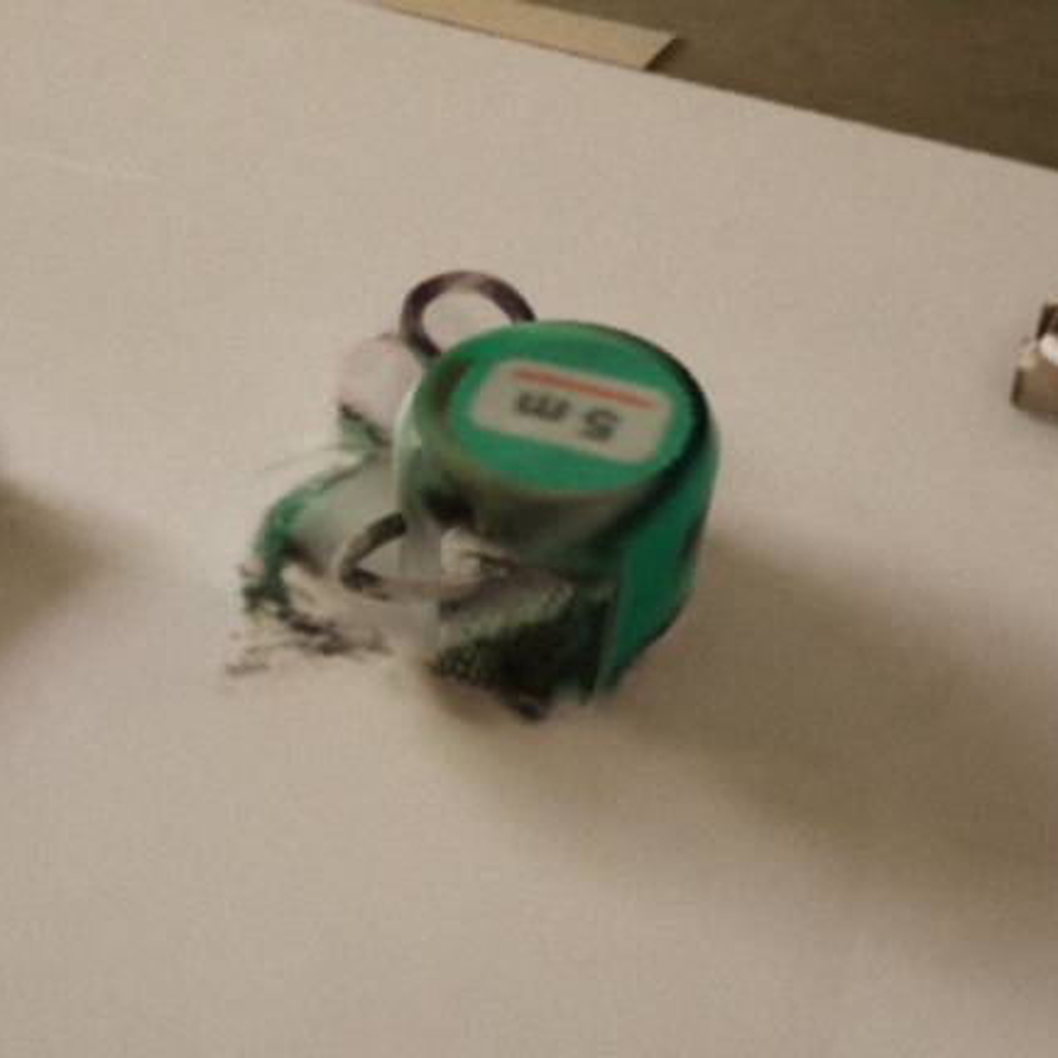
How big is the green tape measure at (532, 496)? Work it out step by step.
Actual size ≈ 7.3 cm
Endpoints: (480, 680), (582, 321)
Size in pixels = √((582 − 480)² + (680 − 321)²) = 373 px
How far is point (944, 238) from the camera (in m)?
0.357
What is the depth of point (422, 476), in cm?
23.3
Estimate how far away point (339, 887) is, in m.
0.216
